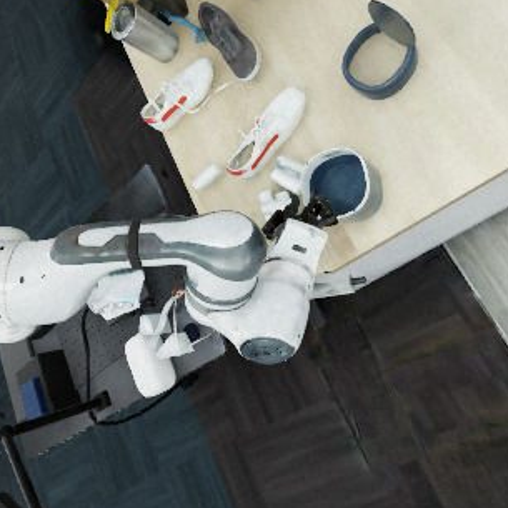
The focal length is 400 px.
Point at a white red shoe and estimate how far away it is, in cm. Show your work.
Pixel: (290, 115)
Edge pixels: (229, 173), (298, 88)
Size in the image = √((298 − 229)² + (173 − 88)²) = 109 px
Physical size ≈ 23.8 cm
Depth = focal length × physical size / size in the image = 400 × 23.8 / 109 = 87.3 cm
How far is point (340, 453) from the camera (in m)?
1.72
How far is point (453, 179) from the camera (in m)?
0.74
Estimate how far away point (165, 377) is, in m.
1.07
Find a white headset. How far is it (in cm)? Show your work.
Pixel: (162, 375)
Edge pixels: (129, 367), (198, 327)
Size in the image = √((198 − 129)² + (367 − 327)²) = 80 px
Physical size ≈ 22.5 cm
Depth = focal length × physical size / size in the image = 400 × 22.5 / 80 = 112.5 cm
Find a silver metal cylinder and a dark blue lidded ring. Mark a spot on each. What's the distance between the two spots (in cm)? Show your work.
Silver metal cylinder: pixel (139, 24), depth ≈ 100.3 cm
Dark blue lidded ring: pixel (393, 20), depth ≈ 70.7 cm
Offset in the image plane ≈ 55.5 cm
Depth offset = 100.3 − 70.7 = 29.6 cm
Total distance = √(offset in the image plane² + depth offset²) = √(55.5² + 29.6²) = 62.9 cm
